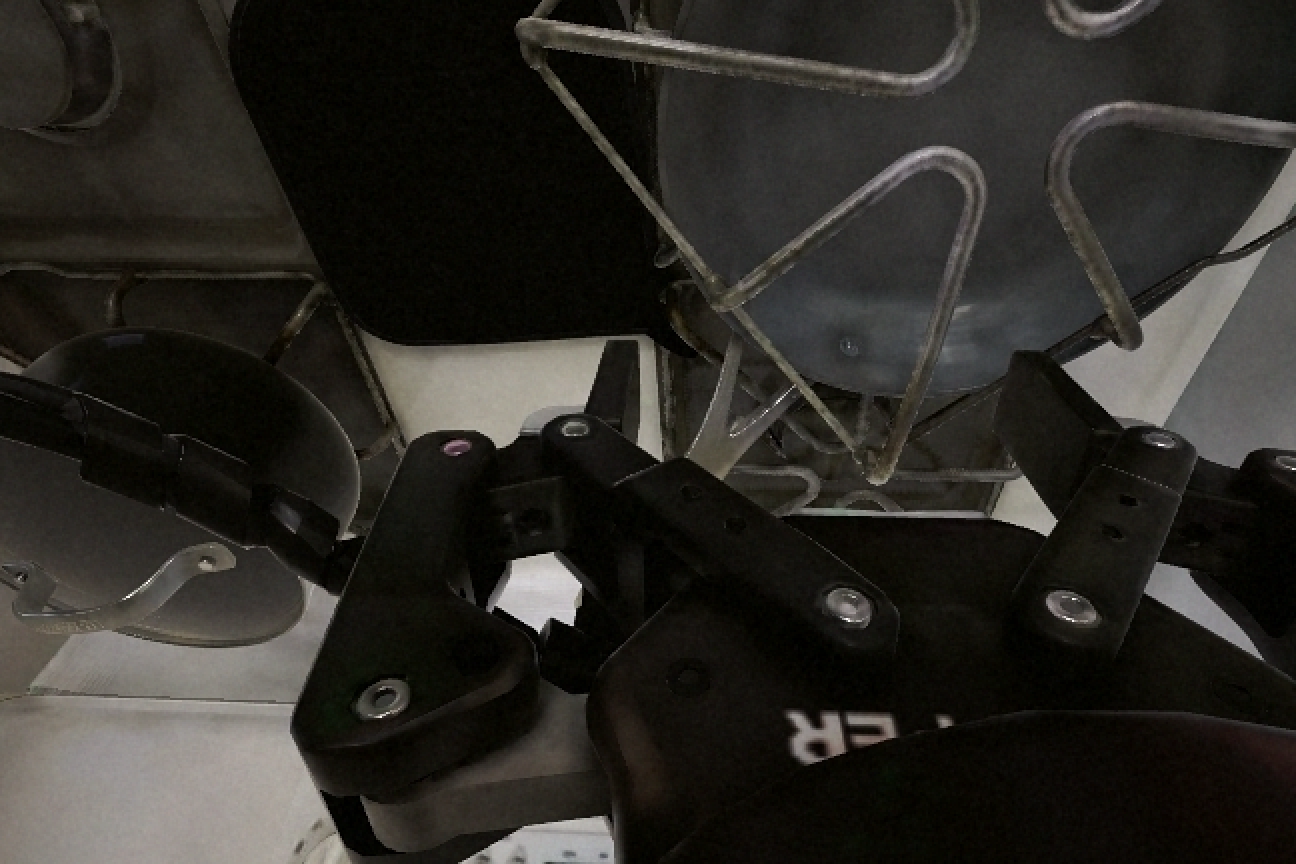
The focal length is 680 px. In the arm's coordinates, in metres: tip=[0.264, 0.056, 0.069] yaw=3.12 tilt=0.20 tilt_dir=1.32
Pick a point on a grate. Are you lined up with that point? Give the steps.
Grate: pixel (1011, 473)
Where the gripper would land: (799, 248)
Error right in the image ≈ 0.149 m
Error up in the image ≈ -0.178 m
Image right, in the arm's axes = (cos(yaw), sin(yaw)) = (cos(3.12), sin(3.12)) = (-1.000, 0.022)
Image up, in the arm's axes = (-sin(yaw), cos(yaw)) = (-0.022, -1.000)
Move = error right × image right + error up × image up = 0.149 × (-1.000, 0.022) + (-0.178) × (-0.022, -1.000) = (-0.145, 0.181) m
Goal = tip + move = (0.264, 0.056) + (-0.145, 0.181) = (0.119, 0.237) m
Distance to move = √((-0.145)² + 0.181²) = 0.232 m
Lined up (within 0.02 m)? 0.232 ≥ 0.02, so no
